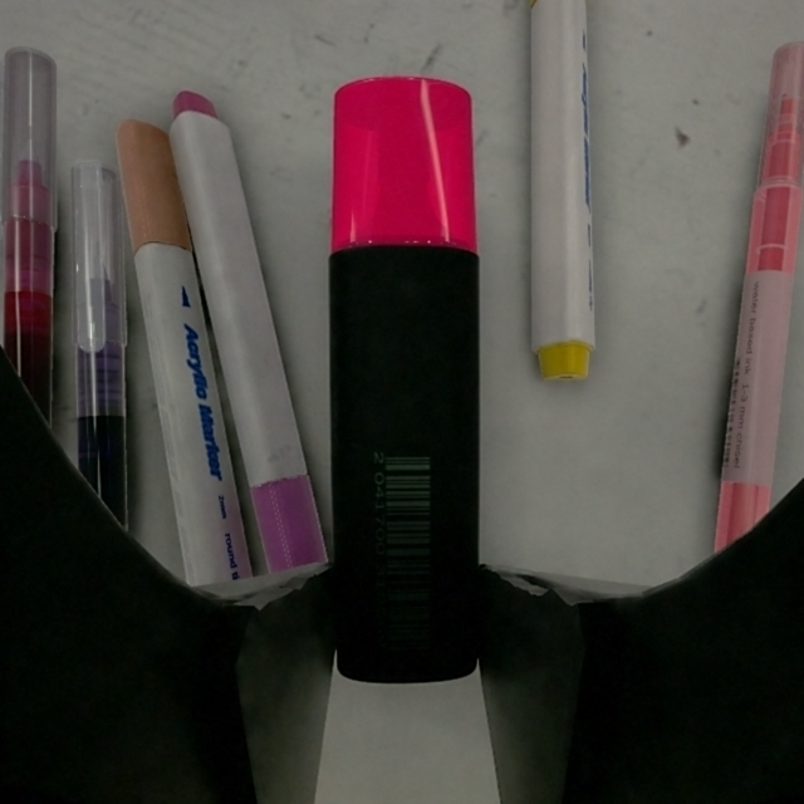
If I'm the end effector, what's the offset to the peach pen cap near (x=166, y=212) from my fingertips? -> left by 5.5 cm; up by 4.1 cm; forward by 6.8 cm
Find the offset of the white pen near (x=160, y=270) from the fingertip point, expressed in the gripper frame. -> left by 5.5 cm; up by 3.1 cm; forward by 5.7 cm
Moving forward 10 cm along where it's aimed, does the hand stay short of the thin pink pen near (x=780, y=224)? -> no
Determine the axial distance between the fingertips and the pink highlighter cap near (x=421, y=179). -> 3.4 cm
